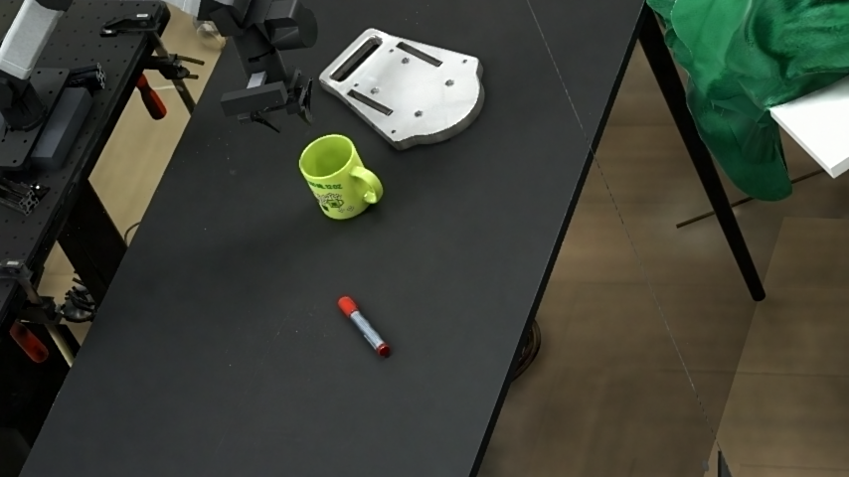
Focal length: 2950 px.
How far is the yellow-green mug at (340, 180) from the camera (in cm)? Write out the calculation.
Actual size ≈ 12.5 cm
Edge pixels: (314, 141), (361, 211)
Size in the image = √((361 − 314)² + (211 − 141)²) = 84 px
Depth = focal length × actual size ÷ size in the image = 2950 × 12.5 ÷ 84 = 439.0 cm
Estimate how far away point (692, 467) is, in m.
4.788
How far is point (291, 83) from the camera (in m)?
4.209
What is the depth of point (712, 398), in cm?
487.0
